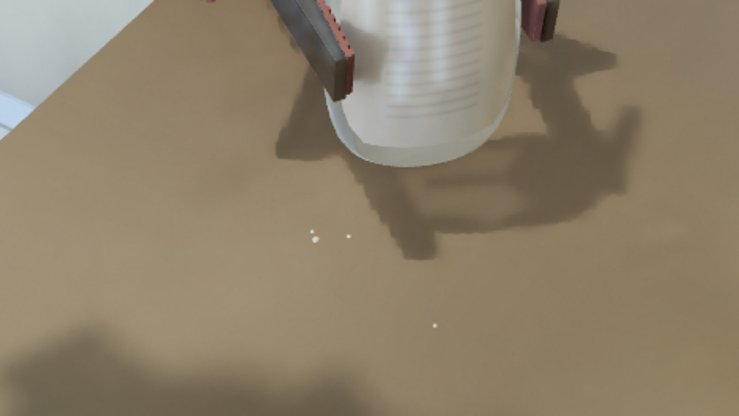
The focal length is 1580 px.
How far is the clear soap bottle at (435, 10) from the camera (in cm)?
52.9
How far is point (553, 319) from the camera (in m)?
0.54
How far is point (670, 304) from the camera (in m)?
0.54
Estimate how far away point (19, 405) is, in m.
0.52
